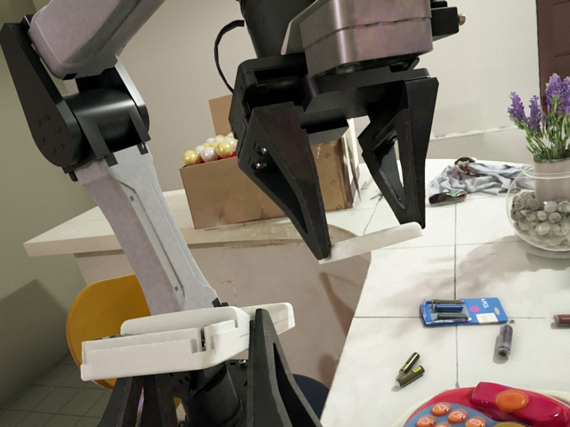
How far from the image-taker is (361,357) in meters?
0.631

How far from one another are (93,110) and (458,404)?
1.440ft

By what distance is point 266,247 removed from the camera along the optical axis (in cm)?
160.5

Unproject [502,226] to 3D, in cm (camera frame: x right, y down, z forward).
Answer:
(46.9, 2.7, 92.2)

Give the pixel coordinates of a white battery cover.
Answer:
(352, 246)

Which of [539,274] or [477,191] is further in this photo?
[477,191]

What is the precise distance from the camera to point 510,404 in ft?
1.224

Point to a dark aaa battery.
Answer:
(401, 381)

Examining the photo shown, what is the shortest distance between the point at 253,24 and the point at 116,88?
0.237 meters

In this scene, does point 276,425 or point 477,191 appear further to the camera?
point 477,191

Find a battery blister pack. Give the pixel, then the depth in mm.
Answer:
[495,314], 644 mm

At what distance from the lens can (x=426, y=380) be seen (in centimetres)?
56.1

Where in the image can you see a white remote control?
(120, 357)

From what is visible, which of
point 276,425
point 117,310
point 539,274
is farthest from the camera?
point 117,310

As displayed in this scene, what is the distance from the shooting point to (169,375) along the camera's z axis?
457 mm

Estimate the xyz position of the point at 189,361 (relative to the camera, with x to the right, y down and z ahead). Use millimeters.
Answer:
(-32, 50, 143)

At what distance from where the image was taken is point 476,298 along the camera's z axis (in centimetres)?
70.2

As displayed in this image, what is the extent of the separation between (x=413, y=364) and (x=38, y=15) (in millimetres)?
581

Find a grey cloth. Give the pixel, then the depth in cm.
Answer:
(496, 178), 109.9 cm

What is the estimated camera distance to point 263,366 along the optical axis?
173mm

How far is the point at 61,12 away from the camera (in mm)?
346

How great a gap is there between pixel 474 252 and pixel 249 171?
28.23 inches
